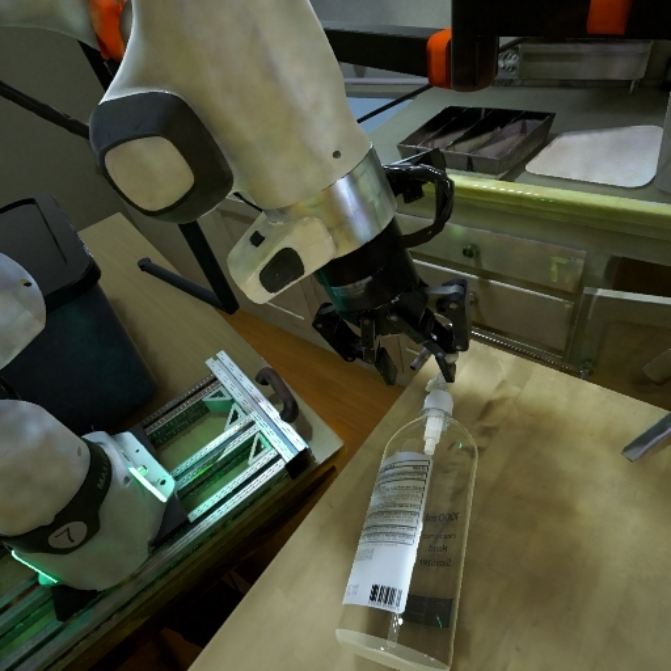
[request] Does the kitchen drawer at (492, 254) lie beyond 200 centimeters of the camera? Answer yes or no.
[reply] No.
[request] Where along the depth axis is the white flat slab at (608, 148), counting from the camera in cm?
[reply] 83.5 centimeters.
[request] How far back from the lens is point (215, 344) in cm?
[reply] 84.3 centimeters.
[request] Please tell me the depth of point (552, 98) as seen from the camera. Report lengths in cm.
[reply] 106.4 centimeters.
[request] In this picture, how far from the camera is the clear pump bottle at (409, 534) in cm?
[reply] 32.8 centimeters.
[request] For this image, determine the depth of the black caddy at (468, 150). Report lengths in cm.
[reply] 94.8 centimeters.
[request] Say the depth of point (357, 329). Report lengths in cm.
[reply] 156.3 centimeters.
